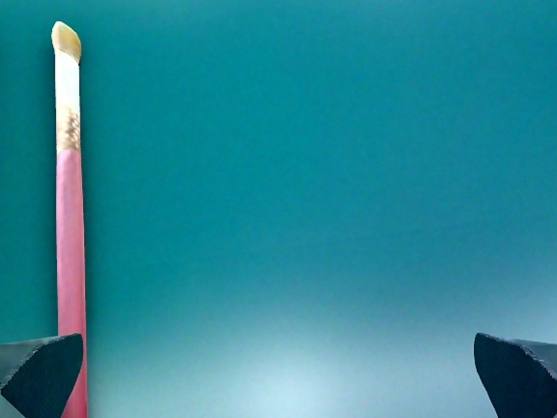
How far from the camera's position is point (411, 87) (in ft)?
1.097

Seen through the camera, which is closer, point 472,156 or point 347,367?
point 347,367

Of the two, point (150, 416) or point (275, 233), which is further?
point (275, 233)

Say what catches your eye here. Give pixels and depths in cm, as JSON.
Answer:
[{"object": "thin brush", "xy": [70, 104], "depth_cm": 31.5}]

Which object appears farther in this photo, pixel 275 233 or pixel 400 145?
pixel 400 145

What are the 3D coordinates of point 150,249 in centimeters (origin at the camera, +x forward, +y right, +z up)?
(28.8, -4.2, -1.3)

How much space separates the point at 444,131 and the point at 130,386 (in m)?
0.145

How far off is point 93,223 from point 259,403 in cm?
8.5

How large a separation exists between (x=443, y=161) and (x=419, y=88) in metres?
0.036

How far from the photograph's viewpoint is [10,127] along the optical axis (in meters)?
0.320

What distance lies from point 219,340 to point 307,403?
3.3cm

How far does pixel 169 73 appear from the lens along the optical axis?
33.8cm

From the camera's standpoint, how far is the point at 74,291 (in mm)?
268

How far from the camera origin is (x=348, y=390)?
258 millimetres

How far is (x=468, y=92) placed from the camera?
13.10 inches

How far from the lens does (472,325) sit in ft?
0.890

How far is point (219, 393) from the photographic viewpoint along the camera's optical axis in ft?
0.842

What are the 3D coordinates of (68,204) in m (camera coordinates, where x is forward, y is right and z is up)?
(0.287, -0.068, 0.001)
